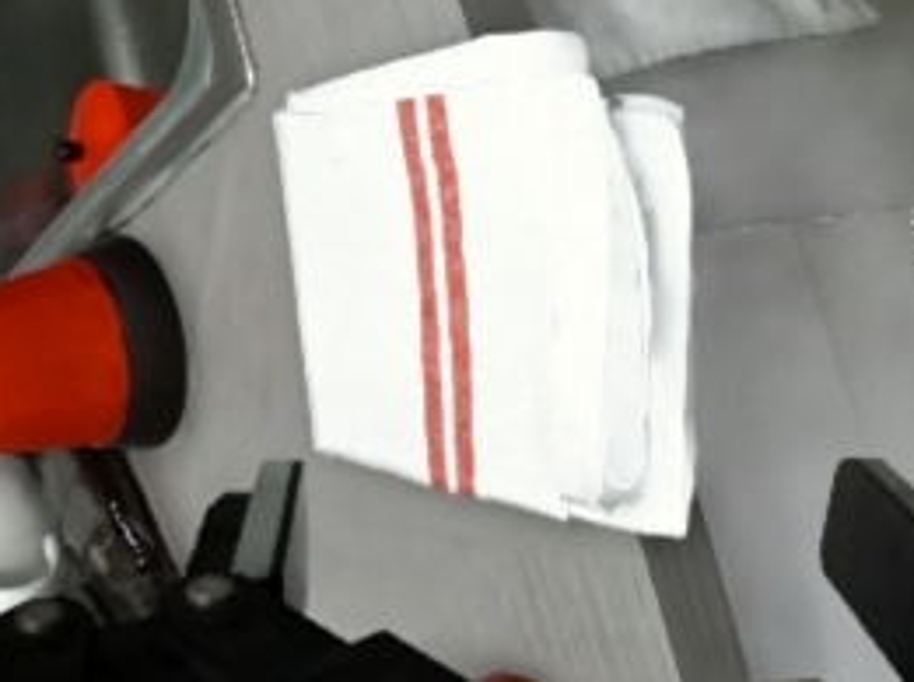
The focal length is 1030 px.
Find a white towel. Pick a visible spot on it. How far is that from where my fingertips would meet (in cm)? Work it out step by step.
Where the fingertips would meet: at (565, 480), depth ≈ 17.1 cm
White towel: at (530, 379), depth ≈ 33.6 cm
Forward = object depth - fingertip depth = 33.6 - 17.1 = 16.5 cm
Right of the fingertips ≈ 1.0 cm
Down from the fingertips ≈ -2.2 cm
Distance = sqrt(forward^2 + right^2 + down^2) = sqrt(16.5^2 + 1.0^2 + (-2.2)^2) = 16.7 cm
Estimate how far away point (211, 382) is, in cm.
49.5
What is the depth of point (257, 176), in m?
0.434
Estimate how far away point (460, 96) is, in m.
0.332
